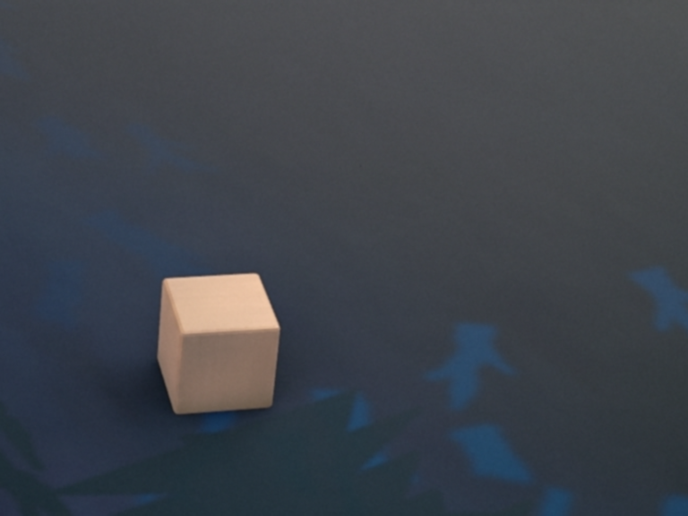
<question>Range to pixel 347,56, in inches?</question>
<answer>20.2</answer>
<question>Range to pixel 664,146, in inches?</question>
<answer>19.2</answer>
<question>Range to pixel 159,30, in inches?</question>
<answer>20.2</answer>
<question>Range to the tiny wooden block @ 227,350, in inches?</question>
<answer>14.4</answer>
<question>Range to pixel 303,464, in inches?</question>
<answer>14.3</answer>
